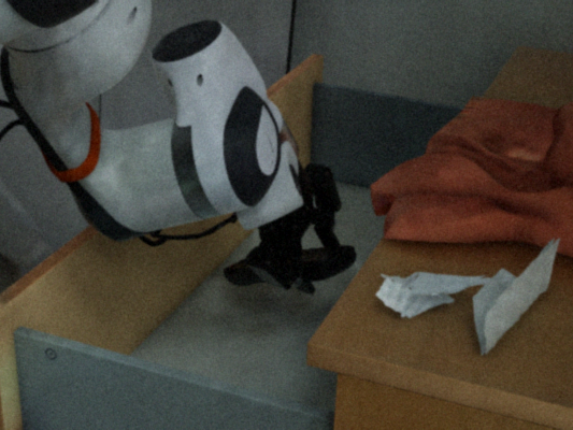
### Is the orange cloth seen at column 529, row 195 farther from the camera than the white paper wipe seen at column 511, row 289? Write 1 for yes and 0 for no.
1

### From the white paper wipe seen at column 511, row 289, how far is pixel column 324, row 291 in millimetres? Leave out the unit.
542

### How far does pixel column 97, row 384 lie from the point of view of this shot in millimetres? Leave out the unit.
1032

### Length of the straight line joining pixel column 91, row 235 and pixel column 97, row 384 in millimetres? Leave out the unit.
180

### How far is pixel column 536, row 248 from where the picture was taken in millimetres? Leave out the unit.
1045

